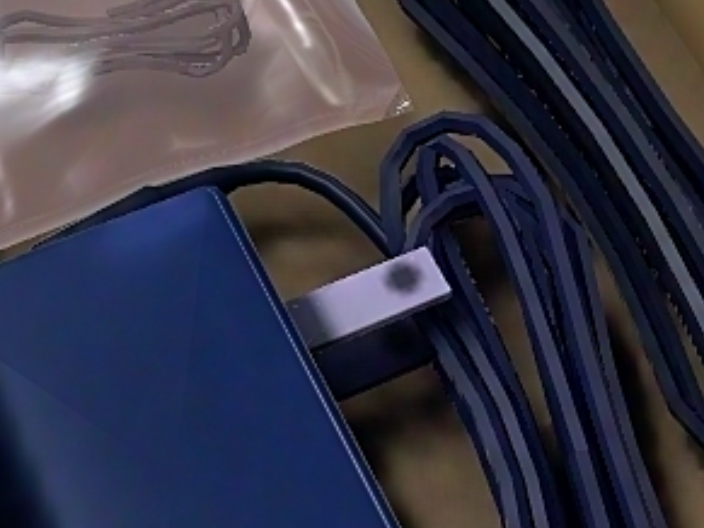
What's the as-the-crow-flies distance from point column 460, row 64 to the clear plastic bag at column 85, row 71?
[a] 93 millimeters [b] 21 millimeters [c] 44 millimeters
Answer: c
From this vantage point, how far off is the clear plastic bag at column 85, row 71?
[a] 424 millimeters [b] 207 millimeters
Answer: b
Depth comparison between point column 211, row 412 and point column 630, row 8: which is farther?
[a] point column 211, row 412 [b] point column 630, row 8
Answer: b
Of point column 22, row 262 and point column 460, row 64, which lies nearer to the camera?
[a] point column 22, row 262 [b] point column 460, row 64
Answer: a
